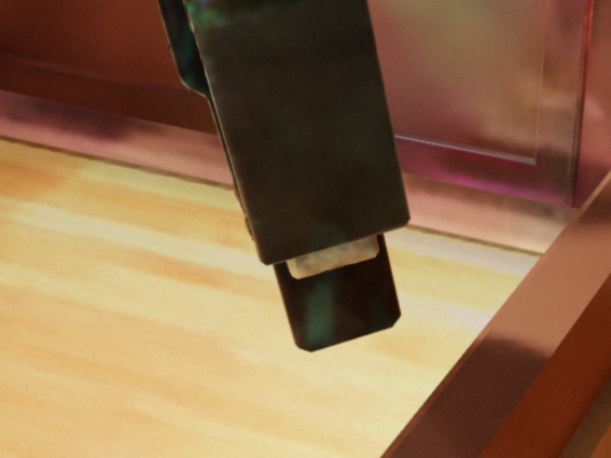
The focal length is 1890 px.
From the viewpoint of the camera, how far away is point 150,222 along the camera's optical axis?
7.821ft

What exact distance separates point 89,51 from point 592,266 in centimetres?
196.1

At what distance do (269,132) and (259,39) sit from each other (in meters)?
0.019

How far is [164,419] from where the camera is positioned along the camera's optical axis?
197.3cm

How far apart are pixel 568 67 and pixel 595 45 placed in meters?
0.038

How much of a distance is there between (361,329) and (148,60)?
1.991 meters

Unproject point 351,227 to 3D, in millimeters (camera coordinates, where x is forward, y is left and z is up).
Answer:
(321, -8, 0)

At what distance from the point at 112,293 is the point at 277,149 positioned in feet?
6.317

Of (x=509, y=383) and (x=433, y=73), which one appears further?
(x=433, y=73)

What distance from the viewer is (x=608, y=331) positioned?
461 millimetres

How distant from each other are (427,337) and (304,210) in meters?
1.828

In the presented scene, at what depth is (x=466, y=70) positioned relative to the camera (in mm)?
2155

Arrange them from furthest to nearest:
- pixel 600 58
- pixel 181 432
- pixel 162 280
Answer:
pixel 162 280 → pixel 600 58 → pixel 181 432

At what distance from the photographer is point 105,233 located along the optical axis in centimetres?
235.5

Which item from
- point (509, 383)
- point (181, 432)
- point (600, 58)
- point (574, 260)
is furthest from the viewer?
point (600, 58)

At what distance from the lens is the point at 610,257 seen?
458mm

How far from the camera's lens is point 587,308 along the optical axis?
1.433 feet

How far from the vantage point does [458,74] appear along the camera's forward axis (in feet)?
7.092

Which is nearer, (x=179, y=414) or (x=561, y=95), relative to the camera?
(x=179, y=414)

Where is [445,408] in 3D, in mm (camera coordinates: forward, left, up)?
(394, -29, -37)

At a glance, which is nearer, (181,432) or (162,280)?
(181,432)

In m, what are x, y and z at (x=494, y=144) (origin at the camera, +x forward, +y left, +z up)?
(2.184, -0.218, 0.097)

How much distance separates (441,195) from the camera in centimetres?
234.8
